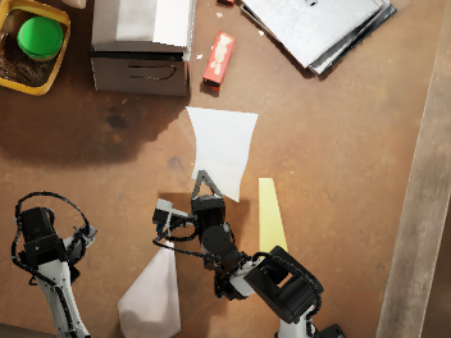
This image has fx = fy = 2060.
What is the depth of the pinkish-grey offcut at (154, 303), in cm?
425.7
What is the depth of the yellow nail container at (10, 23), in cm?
452.7
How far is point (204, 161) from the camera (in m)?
4.21
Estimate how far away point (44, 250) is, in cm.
385.9
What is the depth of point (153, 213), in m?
4.35
